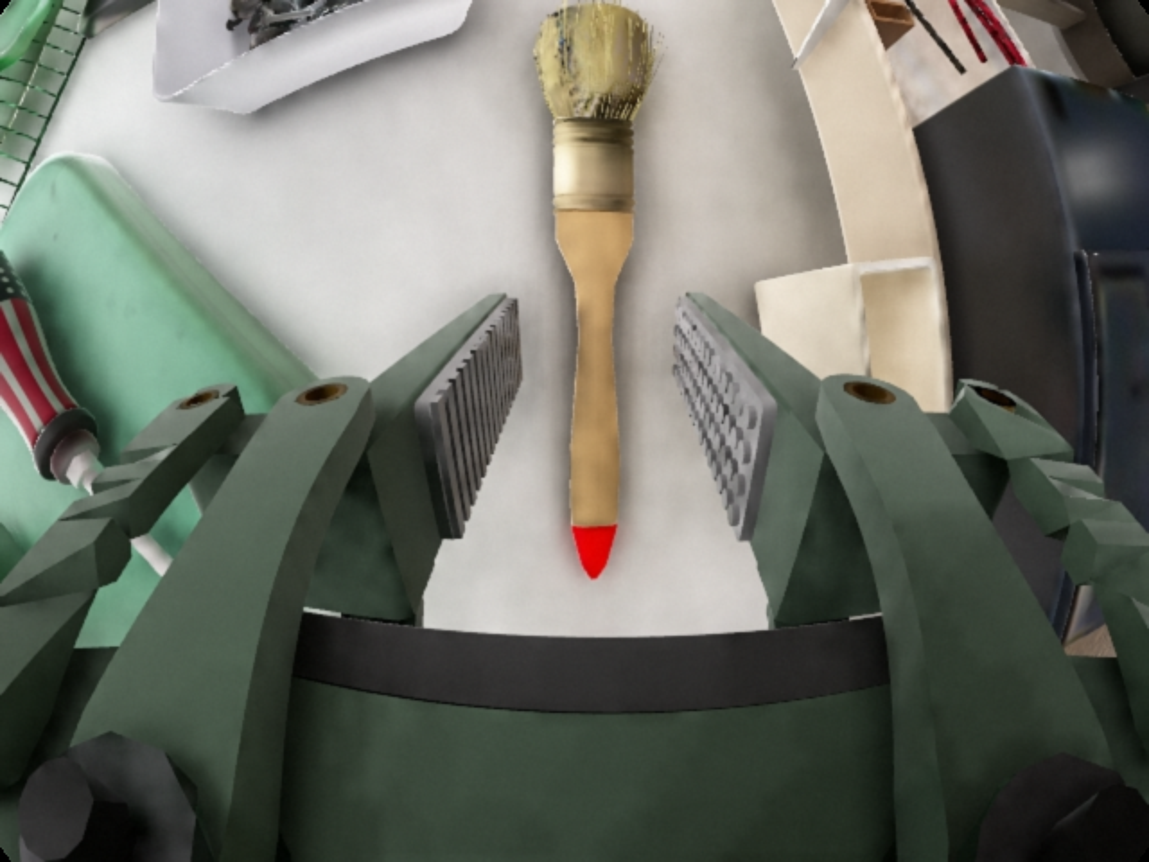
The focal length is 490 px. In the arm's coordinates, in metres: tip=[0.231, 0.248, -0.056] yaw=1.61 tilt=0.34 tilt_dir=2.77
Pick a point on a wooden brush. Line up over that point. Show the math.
Wooden brush: pixel (596, 175)
Going straight down, the gripper lands at: (590, 339)
Error right in the picture ≈ 0.002 m
Error up in the picture ≈ 0.047 m
Picture right, in the arm's axes = (cos(yaw), sin(yaw)) = (cos(1.61), sin(1.61)) = (-0.039, 0.999)
Picture up, in the arm's axes = (-sin(yaw), cos(yaw)) = (-0.999, -0.039)
Move = error right × picture right + error up × picture up = 0.002 × (-0.039, 0.999) + 0.047 × (-0.999, -0.039) = (-0.047, 0.000) m
Goal = tip + move = (0.231, 0.248) + (-0.047, 0.000) = (0.184, 0.248) m
Length of the move = √((-0.047)² + 0.000²) = 0.047 m
Already lined up (within 0.02 m)? 0.047 ≥ 0.02, so no
